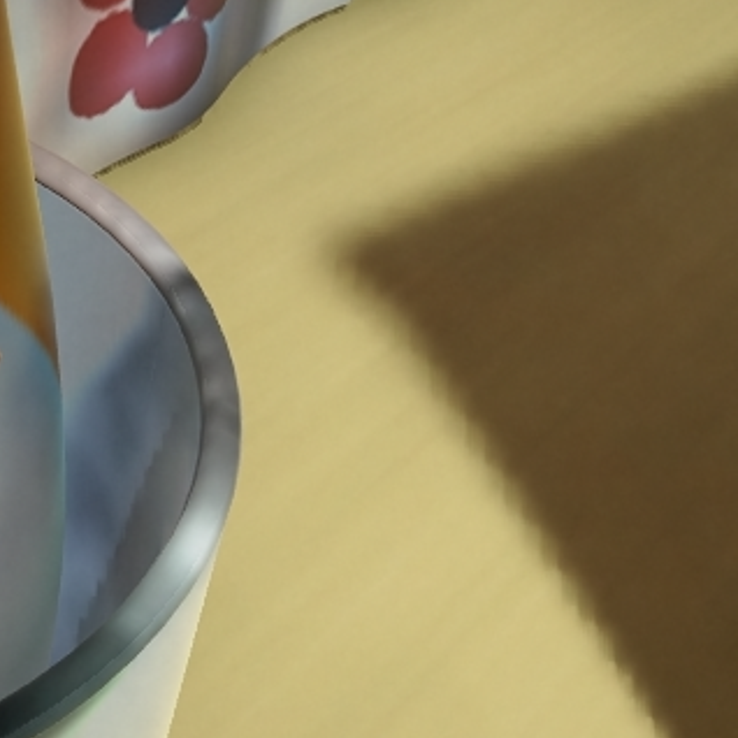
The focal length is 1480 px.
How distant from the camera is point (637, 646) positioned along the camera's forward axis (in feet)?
0.782

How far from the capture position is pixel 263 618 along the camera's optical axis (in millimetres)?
228

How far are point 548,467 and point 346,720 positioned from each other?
7.0 cm

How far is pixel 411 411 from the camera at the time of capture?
0.269 metres

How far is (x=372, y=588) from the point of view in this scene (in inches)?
9.32

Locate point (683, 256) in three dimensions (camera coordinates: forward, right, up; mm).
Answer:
(324, 69, 25)

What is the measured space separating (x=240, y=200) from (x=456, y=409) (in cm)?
6.8

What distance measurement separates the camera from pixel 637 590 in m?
0.247

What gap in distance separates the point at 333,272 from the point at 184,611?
0.179m

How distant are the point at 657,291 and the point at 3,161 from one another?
216mm

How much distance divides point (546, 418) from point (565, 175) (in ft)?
0.273

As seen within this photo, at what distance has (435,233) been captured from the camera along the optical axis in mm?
312

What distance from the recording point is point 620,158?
0.348 metres

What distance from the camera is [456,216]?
31.7 cm

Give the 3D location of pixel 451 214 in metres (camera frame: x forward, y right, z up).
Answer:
(0.318, 0.018, 0.033)

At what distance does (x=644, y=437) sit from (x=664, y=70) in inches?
5.61

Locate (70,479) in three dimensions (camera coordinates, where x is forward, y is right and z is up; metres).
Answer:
(0.172, -0.034, -0.013)

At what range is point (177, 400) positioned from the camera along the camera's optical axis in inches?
5.65
